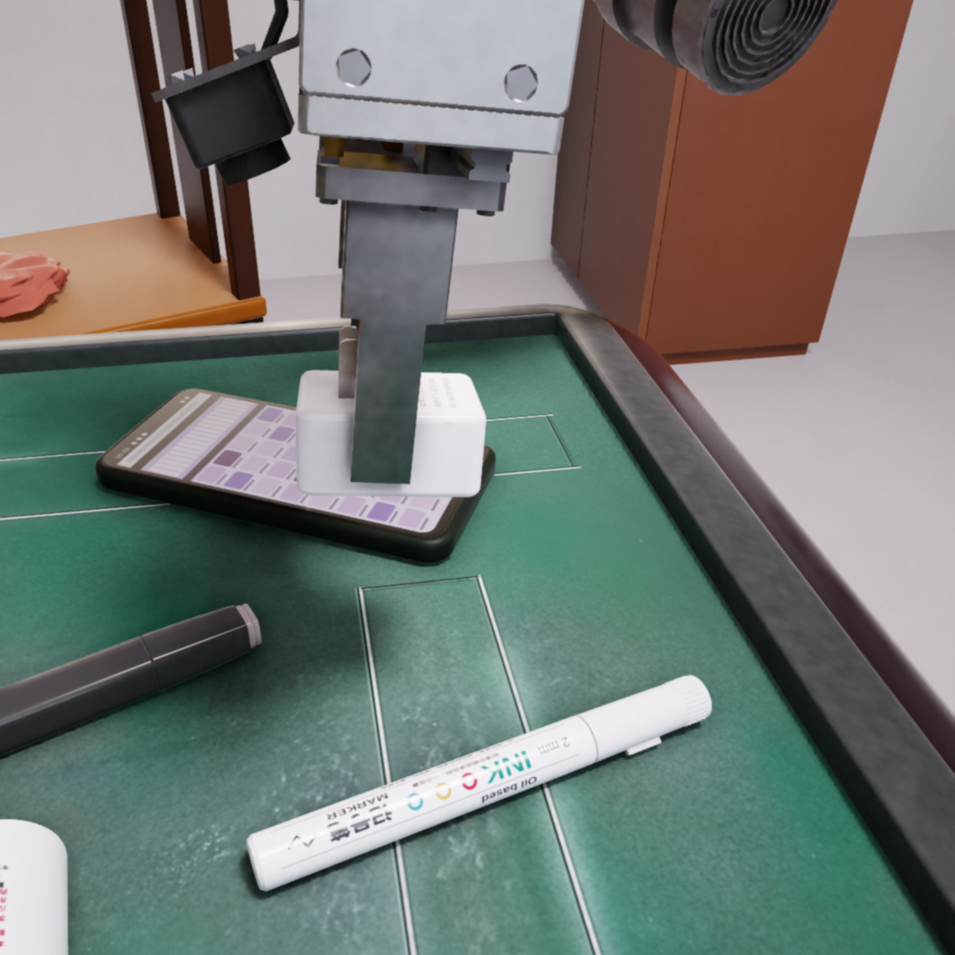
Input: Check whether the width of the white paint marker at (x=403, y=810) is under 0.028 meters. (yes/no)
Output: yes
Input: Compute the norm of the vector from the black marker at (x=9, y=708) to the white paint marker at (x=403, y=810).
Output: ~0.124 meters
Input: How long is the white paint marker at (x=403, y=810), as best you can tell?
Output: ~0.102 meters
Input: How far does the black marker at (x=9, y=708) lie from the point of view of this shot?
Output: ~0.271 meters
